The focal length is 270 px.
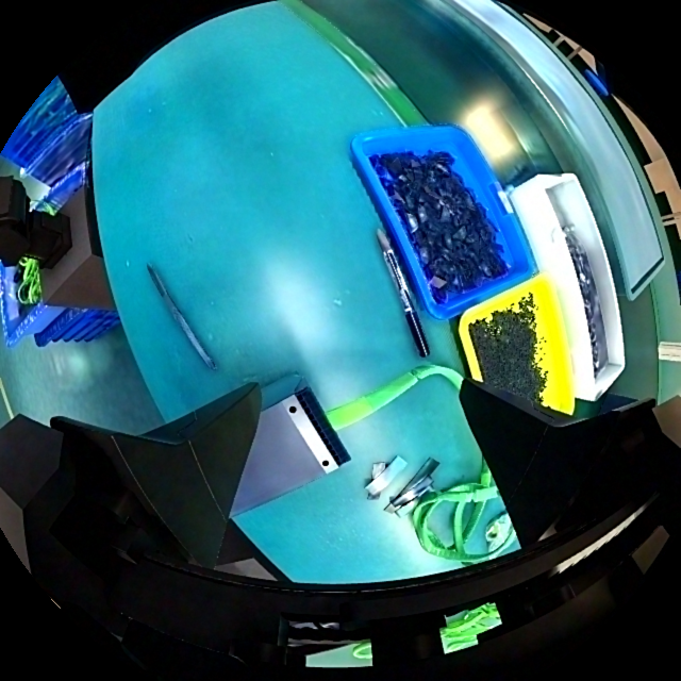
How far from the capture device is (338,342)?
0.278 metres

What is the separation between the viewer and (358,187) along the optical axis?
272 mm

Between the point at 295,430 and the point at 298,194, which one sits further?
the point at 298,194

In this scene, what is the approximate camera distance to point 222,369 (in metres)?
0.265

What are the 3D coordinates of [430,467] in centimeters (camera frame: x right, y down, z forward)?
(11.2, 15.8, 29.5)

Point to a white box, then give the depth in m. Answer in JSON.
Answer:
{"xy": [550, 208], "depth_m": 0.239}

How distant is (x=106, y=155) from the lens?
0.225 meters

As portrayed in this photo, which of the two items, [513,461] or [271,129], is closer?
[513,461]

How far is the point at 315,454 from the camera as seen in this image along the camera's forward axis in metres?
0.169

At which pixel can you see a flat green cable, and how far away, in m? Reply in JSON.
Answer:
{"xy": [436, 550], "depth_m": 0.267}

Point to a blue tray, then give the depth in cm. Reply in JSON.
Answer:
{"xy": [507, 222], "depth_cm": 27.7}

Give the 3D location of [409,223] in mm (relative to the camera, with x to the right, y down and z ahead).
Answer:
(75, -128, 268)

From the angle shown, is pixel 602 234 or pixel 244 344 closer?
pixel 244 344

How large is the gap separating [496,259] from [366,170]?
7.42 inches

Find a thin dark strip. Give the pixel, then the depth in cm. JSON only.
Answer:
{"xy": [177, 315], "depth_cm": 25.1}

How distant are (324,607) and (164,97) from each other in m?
0.548

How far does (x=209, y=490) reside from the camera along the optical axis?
6.1 cm

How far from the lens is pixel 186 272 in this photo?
0.255m

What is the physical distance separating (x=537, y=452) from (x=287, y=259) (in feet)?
0.870

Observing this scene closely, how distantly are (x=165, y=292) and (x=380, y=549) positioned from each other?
0.435 metres

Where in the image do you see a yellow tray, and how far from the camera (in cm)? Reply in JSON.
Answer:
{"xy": [550, 321], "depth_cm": 30.0}

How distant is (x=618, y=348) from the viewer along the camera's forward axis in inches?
10.95
